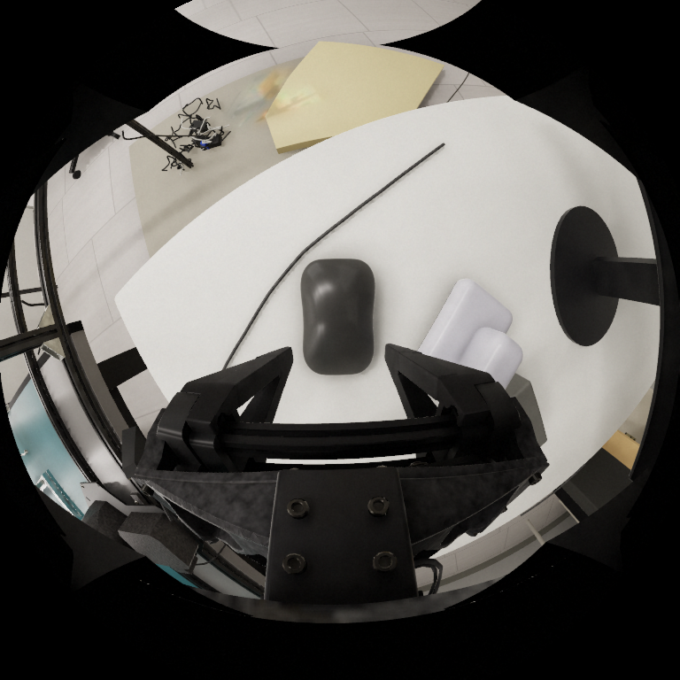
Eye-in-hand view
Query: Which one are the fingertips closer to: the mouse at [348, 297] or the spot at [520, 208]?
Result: the mouse
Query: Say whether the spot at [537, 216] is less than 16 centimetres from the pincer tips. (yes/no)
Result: no
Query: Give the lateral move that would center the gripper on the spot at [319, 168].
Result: left by 1.5 centimetres
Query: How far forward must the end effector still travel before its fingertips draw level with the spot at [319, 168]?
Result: about 12.2 centimetres
